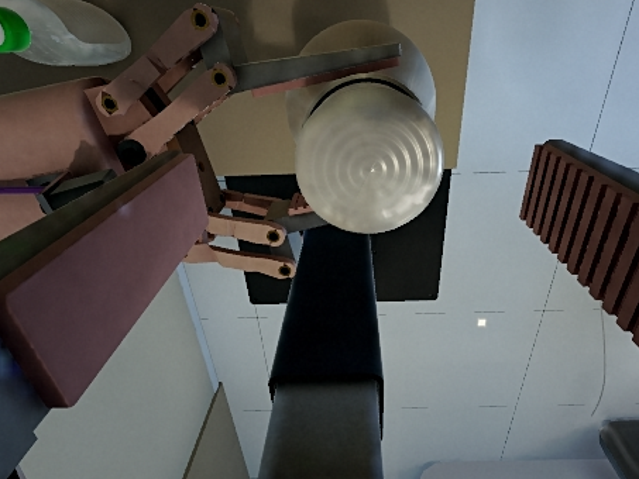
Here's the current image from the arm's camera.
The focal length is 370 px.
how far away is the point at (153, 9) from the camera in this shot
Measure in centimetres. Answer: 38.1 centimetres.
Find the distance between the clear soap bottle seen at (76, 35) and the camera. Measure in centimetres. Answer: 31.6 centimetres.
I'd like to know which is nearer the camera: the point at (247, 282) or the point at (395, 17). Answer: The point at (395, 17).
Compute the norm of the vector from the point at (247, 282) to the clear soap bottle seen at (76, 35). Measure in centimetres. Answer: 83.5 centimetres.
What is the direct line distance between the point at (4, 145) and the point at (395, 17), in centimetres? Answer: 34.5 centimetres.
